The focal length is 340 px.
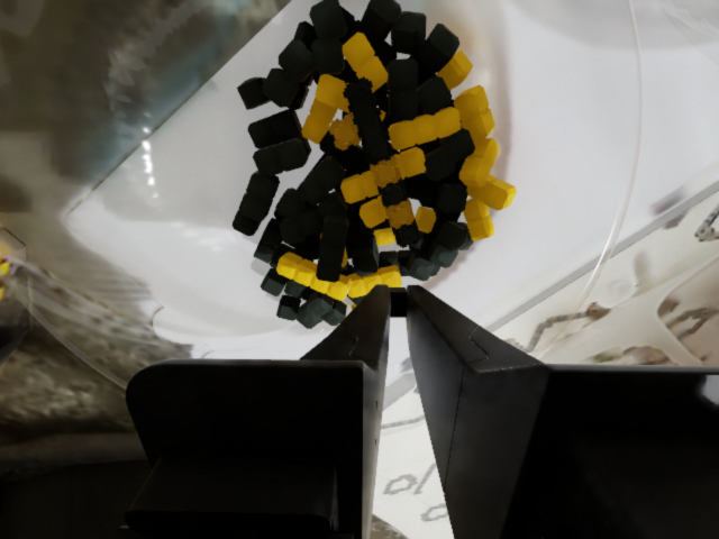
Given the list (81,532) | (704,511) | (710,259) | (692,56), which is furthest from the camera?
(81,532)

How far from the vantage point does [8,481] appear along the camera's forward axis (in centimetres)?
22.3

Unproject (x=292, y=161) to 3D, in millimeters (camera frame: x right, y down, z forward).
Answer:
(-21, -34, 108)

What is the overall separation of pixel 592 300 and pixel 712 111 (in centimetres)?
7.6

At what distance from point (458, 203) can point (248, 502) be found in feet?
0.328

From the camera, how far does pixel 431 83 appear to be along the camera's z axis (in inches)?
3.84

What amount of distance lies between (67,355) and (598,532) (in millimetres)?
219

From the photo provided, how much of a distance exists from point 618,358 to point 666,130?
10.3 centimetres

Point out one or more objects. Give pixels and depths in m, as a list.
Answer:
- black block [409,44]: 0.096 m
- yellow block [473,211]: 0.118 m

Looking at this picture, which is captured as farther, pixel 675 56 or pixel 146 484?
pixel 675 56

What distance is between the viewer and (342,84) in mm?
99

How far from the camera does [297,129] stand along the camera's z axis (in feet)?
0.360

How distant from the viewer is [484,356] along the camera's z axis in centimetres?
6.4

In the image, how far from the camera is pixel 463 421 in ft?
0.209

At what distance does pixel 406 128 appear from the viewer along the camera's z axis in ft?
0.339

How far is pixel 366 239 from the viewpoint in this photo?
0.416ft

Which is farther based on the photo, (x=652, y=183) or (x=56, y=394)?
(x=56, y=394)

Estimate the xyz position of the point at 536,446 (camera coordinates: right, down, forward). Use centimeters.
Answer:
(2.2, 2.2, 4.3)
